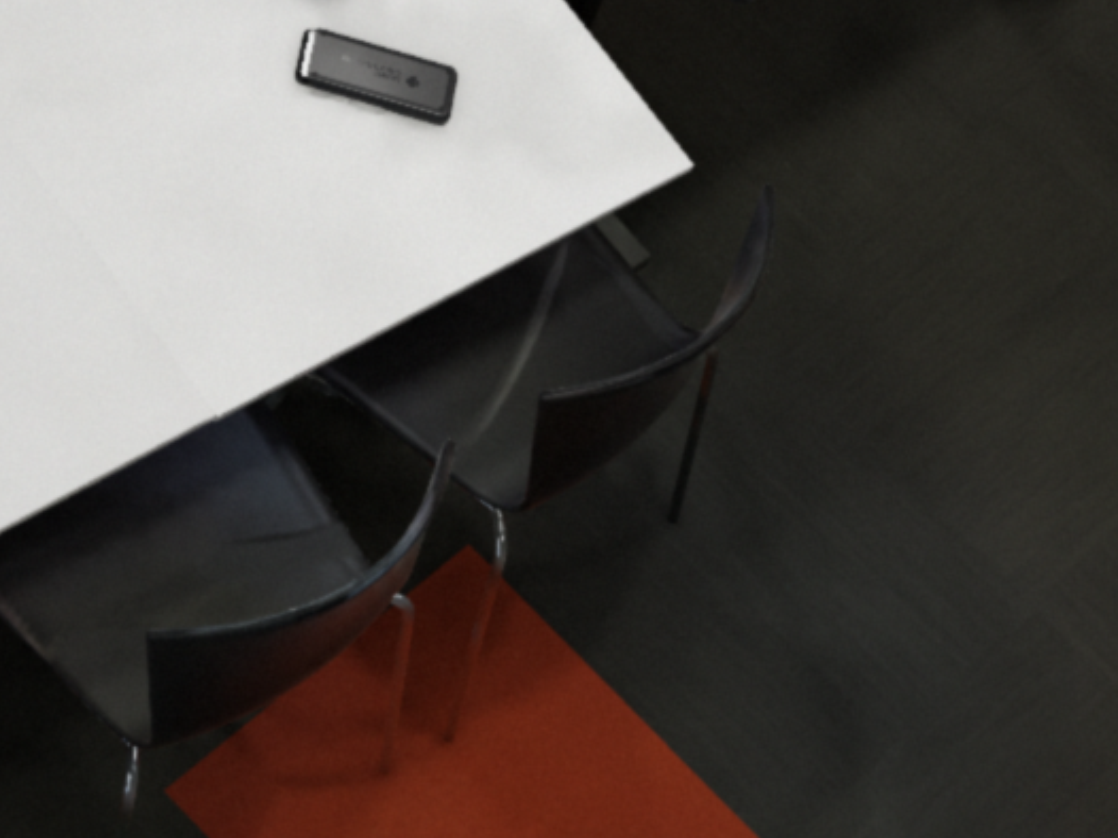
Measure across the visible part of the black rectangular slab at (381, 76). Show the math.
Physical size ≈ 18.8 cm
Edge pixels: (310, 56), (454, 98)
Size in the image = √((454 - 310)² + (98 - 56)²) = 150 px
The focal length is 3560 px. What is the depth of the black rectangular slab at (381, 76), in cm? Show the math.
Distance from the camera = focal length × physical size / size in the image = 3560 × 18.8 / 150 = 446.2 cm
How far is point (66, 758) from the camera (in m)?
4.797
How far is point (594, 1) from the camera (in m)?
4.988
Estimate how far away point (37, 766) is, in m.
4.781
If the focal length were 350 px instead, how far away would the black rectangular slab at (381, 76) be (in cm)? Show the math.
Distance from the camera = focal length × physical size / size in the image = 350 × 18.8 / 150 = 43.9 cm
